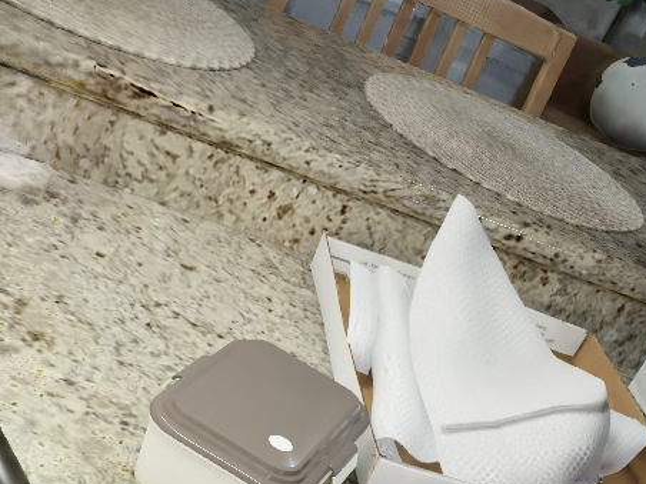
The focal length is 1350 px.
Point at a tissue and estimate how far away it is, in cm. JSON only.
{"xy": [17, 172], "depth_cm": 125.3}
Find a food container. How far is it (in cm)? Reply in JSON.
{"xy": [220, 450], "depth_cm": 88.8}
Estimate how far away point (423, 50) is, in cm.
208.1
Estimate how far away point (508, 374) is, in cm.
118.8
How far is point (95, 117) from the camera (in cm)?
131.0
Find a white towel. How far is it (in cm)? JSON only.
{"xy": [482, 429], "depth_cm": 110.4}
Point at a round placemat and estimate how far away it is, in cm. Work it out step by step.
Location: (453, 114)
Edges: (366, 79), (640, 227)
Size in the image = sqrt((640 - 366)^2 + (227 - 79)^2) = 311 px
True size ≈ 37.7 cm
Depth = focal length * true size / size in the image = 1350 * 37.7 / 311 = 163.6 cm
